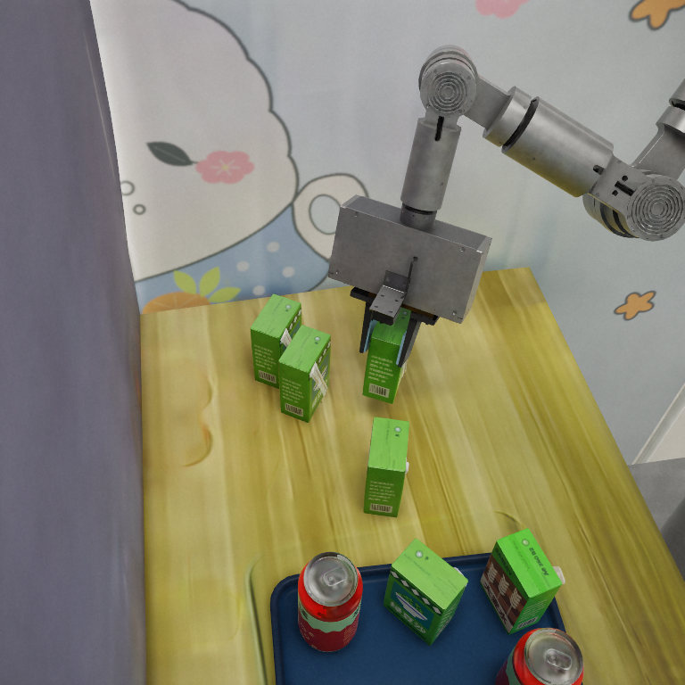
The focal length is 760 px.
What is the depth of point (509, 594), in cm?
74.2
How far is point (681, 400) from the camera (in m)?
1.54
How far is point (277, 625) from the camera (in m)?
0.77
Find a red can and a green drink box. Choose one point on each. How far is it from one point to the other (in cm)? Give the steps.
Red can: at (324, 601), depth: about 68.6 cm
Green drink box: at (523, 599), depth: about 71.5 cm
Gap in the image plane: about 18.6 cm
Depth gap = 71.5 - 68.6 = 2.9 cm
Distance = sqrt(gap in the image plane^2 + depth gap^2) = sqrt(18.6^2 + 2.9^2) = 18.8 cm
